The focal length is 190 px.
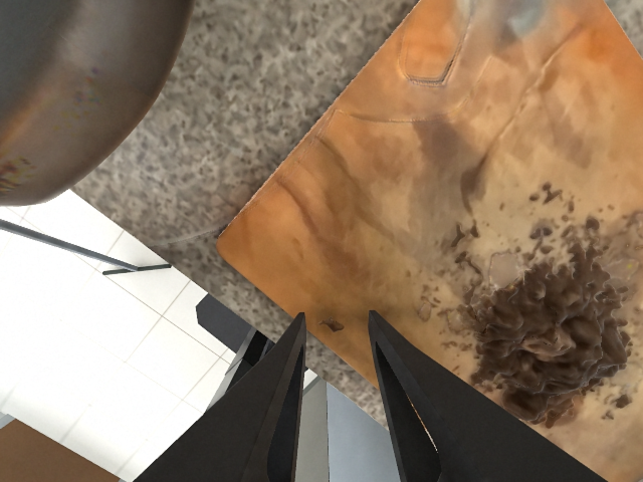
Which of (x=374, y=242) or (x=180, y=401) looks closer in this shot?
(x=374, y=242)

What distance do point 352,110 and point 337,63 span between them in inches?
1.22

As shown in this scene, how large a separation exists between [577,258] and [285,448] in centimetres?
17.1

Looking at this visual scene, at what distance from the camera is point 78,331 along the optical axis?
1186 millimetres

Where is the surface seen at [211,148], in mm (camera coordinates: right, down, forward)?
(-62, -52, 109)

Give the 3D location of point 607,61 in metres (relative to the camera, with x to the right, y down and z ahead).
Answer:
(0.134, -0.084, 0.091)

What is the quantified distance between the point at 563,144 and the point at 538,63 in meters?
0.040

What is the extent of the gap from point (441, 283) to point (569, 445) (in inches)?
6.03

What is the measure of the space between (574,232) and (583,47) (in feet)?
0.289

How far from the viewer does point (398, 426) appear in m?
0.072

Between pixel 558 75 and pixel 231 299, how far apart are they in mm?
209

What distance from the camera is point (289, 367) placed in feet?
0.215

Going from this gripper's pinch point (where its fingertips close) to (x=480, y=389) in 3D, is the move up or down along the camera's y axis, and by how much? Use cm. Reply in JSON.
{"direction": "down", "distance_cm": 5.2}

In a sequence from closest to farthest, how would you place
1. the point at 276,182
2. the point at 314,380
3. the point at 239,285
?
the point at 276,182, the point at 239,285, the point at 314,380

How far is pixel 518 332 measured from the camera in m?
0.106

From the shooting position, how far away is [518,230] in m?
0.105

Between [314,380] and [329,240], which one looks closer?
[329,240]

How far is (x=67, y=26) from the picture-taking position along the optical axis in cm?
2.6

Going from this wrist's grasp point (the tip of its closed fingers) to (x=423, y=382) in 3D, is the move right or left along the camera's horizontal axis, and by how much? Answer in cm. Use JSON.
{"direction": "right", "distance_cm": 1.9}

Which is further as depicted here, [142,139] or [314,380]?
[314,380]

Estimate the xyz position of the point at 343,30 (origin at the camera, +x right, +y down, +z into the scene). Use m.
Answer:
(0.011, -0.108, 0.099)

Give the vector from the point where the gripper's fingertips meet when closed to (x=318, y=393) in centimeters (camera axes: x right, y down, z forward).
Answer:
(-2.2, 78.7, 95.2)

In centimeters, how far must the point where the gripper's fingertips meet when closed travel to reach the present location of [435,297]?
5.9

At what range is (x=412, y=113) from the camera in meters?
0.095

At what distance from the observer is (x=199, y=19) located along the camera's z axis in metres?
0.098

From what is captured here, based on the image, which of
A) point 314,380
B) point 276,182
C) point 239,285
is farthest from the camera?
point 314,380

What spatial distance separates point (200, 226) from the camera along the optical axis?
0.383 feet
